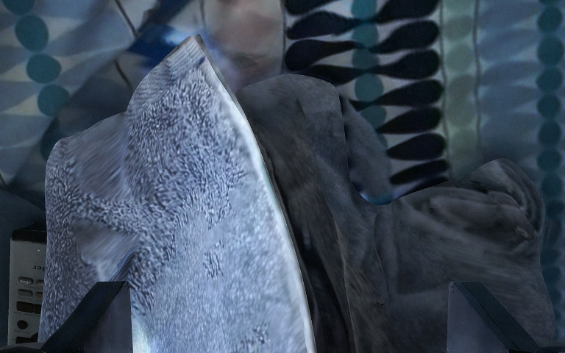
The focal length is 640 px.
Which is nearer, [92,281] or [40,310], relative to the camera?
[92,281]

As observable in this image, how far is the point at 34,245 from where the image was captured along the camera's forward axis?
14.12 inches

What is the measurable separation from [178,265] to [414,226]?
0.156 m

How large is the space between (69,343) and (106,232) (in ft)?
0.733

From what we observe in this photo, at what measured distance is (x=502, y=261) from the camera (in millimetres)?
385

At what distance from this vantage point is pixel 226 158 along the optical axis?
0.989ft

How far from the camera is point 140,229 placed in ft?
1.074

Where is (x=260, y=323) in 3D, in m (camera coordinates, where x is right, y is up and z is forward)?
(-0.010, -0.062, 0.272)

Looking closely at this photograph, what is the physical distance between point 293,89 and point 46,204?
150mm

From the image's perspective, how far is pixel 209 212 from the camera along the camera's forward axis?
0.307 meters

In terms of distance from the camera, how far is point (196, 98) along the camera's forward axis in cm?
30.9

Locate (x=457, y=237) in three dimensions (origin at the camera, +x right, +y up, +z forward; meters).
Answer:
(0.107, -0.038, 0.391)

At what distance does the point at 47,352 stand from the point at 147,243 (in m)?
0.222

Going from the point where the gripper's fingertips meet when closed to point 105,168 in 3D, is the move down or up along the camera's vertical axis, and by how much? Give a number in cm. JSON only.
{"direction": "up", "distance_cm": 3.6}

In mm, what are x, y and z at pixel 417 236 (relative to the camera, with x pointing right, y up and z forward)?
(83, -37, 393)

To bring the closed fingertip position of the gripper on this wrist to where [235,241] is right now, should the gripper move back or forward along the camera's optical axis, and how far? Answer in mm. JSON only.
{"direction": "forward", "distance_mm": 135}

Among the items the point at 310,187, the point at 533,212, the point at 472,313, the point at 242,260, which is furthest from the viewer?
the point at 533,212

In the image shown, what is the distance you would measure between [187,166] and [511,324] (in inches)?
8.48

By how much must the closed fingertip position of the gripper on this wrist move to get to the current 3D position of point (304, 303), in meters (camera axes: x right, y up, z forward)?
(0.008, -0.021, 0.114)

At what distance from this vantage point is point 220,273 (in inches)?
11.48

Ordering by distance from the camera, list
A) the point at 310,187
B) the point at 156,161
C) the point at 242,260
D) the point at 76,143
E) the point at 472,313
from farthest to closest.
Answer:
the point at 310,187
the point at 76,143
the point at 156,161
the point at 242,260
the point at 472,313

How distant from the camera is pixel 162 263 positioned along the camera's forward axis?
330mm

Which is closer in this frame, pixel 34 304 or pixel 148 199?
pixel 148 199

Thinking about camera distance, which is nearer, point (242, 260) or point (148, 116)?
point (242, 260)

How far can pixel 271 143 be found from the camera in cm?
35.4

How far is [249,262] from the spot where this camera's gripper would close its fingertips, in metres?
0.131

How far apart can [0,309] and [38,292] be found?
5.0 cm
